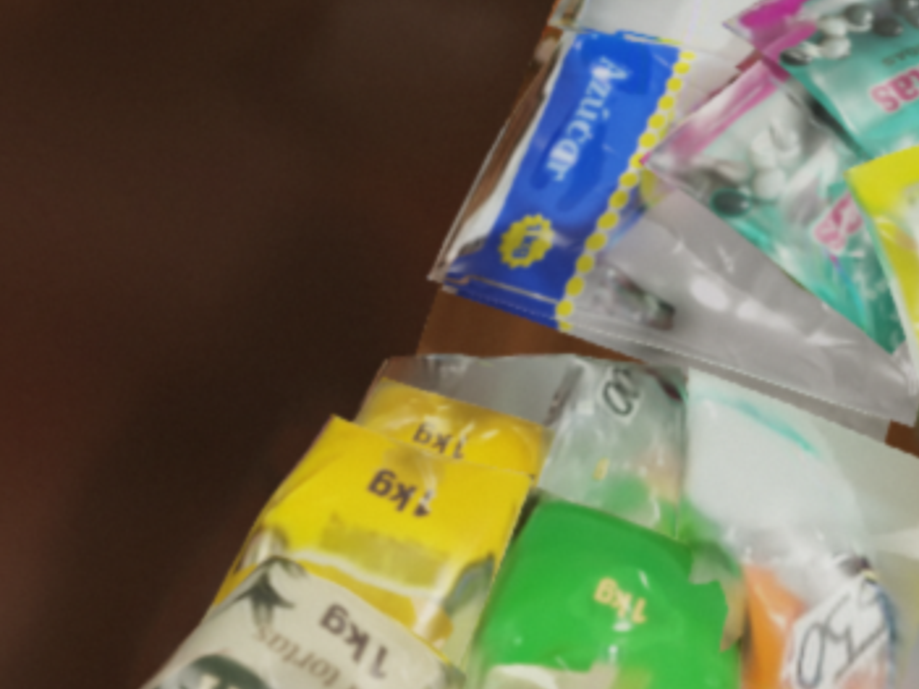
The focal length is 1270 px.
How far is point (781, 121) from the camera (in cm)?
56.7
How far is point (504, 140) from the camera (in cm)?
62.8
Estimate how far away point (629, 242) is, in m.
0.590
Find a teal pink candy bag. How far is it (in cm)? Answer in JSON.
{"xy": [739, 174], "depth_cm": 56.4}
